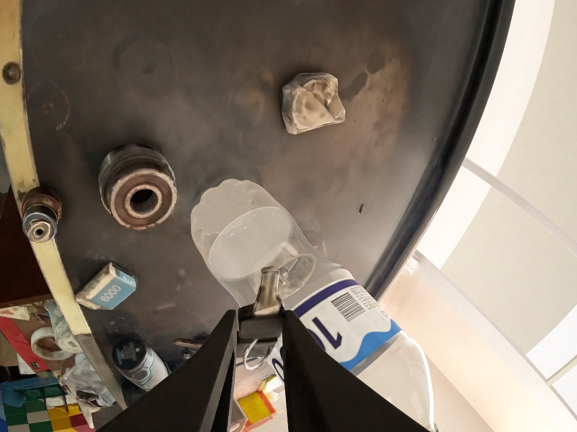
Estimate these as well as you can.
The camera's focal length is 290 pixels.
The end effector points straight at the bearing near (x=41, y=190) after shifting 5.9 inches to the left and 1.1 inches up.
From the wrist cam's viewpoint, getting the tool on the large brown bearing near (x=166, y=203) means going up.
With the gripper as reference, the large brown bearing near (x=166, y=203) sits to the left.
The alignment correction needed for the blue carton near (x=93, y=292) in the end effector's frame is 5.9 inches to the left and 3.1 inches down.
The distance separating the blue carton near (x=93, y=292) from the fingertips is 7.7 inches.
